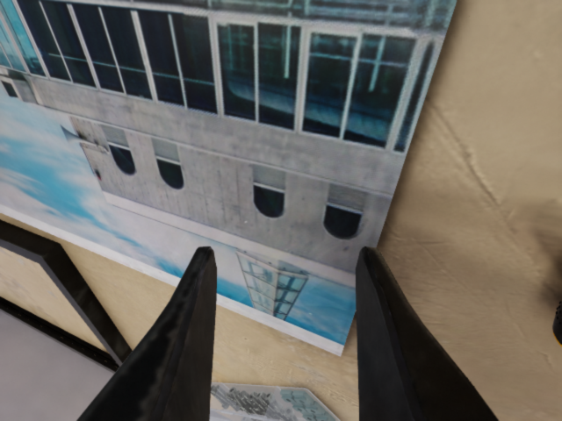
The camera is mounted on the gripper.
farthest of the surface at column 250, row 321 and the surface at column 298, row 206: the surface at column 250, row 321
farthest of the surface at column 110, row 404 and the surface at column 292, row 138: the surface at column 292, row 138
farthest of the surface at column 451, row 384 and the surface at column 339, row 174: the surface at column 339, row 174
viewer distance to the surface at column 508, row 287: 13.3 cm
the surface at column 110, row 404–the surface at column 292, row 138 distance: 10.2 cm
